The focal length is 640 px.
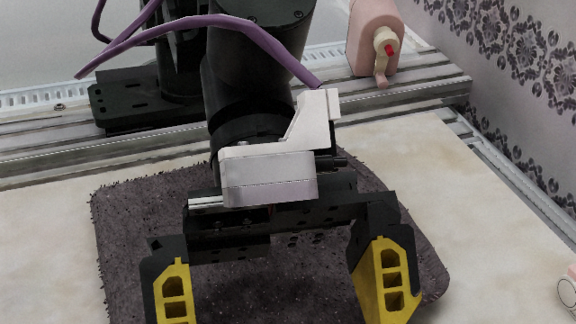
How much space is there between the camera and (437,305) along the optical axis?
0.469 m

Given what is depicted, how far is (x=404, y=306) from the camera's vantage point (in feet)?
1.145

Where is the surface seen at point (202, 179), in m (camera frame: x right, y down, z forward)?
(-0.071, 0.014, 0.531)

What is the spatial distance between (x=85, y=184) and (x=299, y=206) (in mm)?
283

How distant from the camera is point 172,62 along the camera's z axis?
2.019ft

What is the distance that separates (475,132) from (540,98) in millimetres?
107

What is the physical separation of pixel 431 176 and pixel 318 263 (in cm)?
18.4

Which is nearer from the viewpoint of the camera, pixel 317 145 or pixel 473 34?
pixel 317 145

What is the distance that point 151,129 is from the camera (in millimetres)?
642

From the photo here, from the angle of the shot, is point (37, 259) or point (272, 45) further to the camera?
point (37, 259)

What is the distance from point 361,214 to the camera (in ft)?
1.202

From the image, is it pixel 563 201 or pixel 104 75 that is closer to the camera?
pixel 563 201

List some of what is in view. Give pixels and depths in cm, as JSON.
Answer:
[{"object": "pink pencil sharpener", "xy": [380, 53], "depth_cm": 68.7}]

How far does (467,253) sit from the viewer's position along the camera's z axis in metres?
0.513

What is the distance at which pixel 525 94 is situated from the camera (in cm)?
66.3

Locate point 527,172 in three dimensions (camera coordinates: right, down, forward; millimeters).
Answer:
(254, 11, 682)

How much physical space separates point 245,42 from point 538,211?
0.376 m

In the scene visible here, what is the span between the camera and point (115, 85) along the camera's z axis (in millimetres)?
664
